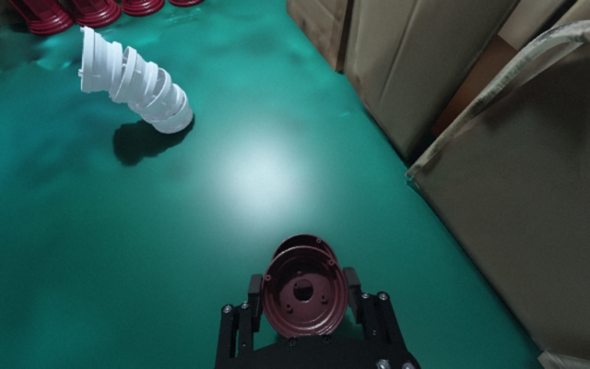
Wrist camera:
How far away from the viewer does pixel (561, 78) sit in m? 0.115
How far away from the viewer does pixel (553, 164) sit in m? 0.132
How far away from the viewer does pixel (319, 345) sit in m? 0.105
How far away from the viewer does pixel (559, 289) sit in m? 0.156
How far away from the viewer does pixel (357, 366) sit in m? 0.096
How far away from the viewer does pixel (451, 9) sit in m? 0.150
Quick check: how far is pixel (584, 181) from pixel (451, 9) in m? 0.131
